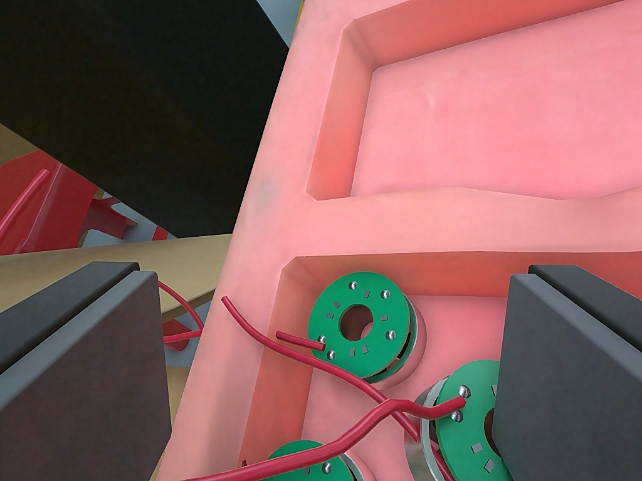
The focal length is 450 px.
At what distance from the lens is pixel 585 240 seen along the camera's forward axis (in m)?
0.075

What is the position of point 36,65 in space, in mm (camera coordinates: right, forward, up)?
(-175, 280, 108)

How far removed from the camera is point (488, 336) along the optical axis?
93 mm

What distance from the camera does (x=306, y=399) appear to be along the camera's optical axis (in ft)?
0.348

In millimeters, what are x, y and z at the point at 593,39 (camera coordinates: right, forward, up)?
(68, 114, 51)

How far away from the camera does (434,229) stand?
0.090 metres

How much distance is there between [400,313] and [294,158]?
0.170 feet

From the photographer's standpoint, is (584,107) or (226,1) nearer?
(584,107)

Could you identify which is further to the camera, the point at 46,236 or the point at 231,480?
the point at 46,236

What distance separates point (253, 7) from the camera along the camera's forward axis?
1.258 feet

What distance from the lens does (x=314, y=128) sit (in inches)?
4.79

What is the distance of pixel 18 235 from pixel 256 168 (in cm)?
92.2

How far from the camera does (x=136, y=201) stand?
41.9 cm

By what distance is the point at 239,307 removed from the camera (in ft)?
0.345

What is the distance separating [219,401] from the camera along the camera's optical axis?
96mm

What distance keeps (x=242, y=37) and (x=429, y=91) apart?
0.910ft

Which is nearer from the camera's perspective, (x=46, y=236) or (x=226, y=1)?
(x=226, y=1)

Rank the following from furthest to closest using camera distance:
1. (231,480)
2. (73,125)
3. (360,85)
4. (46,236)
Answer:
1. (46,236)
2. (73,125)
3. (360,85)
4. (231,480)

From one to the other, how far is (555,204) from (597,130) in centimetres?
3.5

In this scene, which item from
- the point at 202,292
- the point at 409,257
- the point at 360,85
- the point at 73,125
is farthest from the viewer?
the point at 73,125

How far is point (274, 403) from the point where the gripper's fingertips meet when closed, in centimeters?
3.8

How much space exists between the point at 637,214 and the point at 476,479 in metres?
0.049

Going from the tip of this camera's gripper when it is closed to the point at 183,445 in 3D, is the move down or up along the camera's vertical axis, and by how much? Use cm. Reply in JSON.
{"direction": "down", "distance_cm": 2.6}

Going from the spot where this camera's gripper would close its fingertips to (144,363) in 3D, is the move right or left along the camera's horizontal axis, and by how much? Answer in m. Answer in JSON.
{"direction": "left", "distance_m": 0.024}

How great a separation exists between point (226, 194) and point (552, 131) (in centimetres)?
31.1

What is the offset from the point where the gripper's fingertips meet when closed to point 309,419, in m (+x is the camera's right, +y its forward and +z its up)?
(-0.004, 0.038, -0.024)

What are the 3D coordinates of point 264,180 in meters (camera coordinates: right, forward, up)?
(-0.015, 0.122, 0.016)
